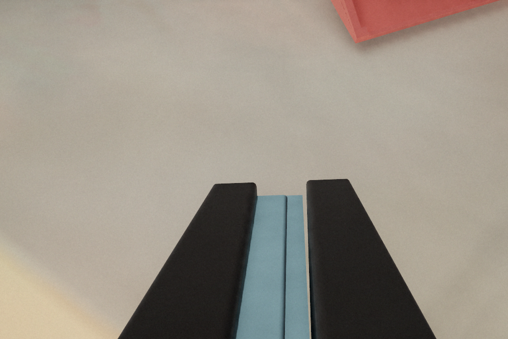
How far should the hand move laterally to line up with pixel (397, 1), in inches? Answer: From here, 1.2 in to the right.
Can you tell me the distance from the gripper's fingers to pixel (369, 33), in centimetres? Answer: Pixel (369, 33) is 12.7 cm away.
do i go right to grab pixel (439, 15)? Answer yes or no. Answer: Yes.
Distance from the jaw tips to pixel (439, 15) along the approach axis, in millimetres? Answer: Close to 132 mm.
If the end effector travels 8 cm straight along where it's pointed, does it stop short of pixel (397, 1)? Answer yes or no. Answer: Yes.
